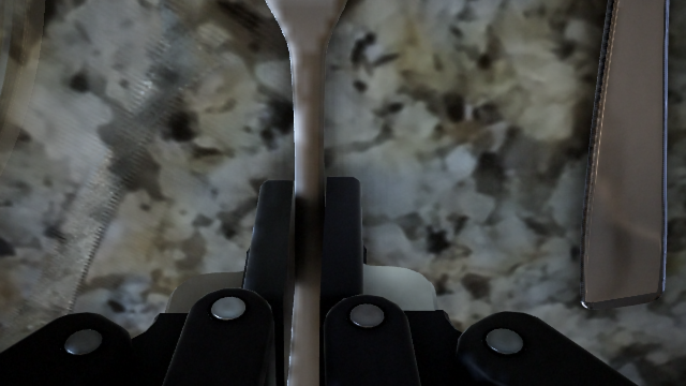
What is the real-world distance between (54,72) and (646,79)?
110 millimetres

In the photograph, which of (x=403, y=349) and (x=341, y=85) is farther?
(x=341, y=85)

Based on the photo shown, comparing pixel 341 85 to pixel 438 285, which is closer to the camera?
pixel 341 85

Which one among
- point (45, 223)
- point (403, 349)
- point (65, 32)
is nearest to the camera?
point (403, 349)

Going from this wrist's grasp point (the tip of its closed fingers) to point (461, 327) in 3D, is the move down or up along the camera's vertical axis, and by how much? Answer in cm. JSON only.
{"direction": "down", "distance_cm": 2.5}

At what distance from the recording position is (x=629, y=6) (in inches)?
5.09

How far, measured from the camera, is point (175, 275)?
16.5cm

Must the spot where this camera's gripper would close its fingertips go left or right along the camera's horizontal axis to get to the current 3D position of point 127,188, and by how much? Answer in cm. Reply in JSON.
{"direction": "left", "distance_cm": 3.8}

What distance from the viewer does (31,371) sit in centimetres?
9.4

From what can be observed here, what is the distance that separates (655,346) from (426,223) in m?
0.066

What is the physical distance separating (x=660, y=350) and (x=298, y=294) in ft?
0.294

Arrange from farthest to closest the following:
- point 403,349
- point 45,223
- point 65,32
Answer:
1. point 45,223
2. point 65,32
3. point 403,349

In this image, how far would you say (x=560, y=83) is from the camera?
14.3cm

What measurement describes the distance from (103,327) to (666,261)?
0.121 metres

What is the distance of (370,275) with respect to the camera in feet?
0.393

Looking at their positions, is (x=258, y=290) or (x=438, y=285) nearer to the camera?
(x=258, y=290)

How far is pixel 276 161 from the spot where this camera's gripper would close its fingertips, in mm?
14

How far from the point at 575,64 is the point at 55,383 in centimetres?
10.4

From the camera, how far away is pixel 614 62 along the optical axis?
136 mm

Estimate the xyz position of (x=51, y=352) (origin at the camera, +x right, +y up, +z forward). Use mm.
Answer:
(-38, -21, 97)

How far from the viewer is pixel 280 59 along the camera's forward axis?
0.140 meters

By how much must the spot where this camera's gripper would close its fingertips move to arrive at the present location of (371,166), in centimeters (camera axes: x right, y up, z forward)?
(1.2, 1.1, 0.3)

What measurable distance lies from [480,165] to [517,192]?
10 millimetres

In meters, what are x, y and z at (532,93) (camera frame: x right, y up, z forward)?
(0.036, 0.019, 0.144)

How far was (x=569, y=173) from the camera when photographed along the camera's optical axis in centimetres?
15.3

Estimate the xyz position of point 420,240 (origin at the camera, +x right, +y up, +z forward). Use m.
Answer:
(0.017, -0.010, 0.161)

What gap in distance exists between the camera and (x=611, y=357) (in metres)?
0.178
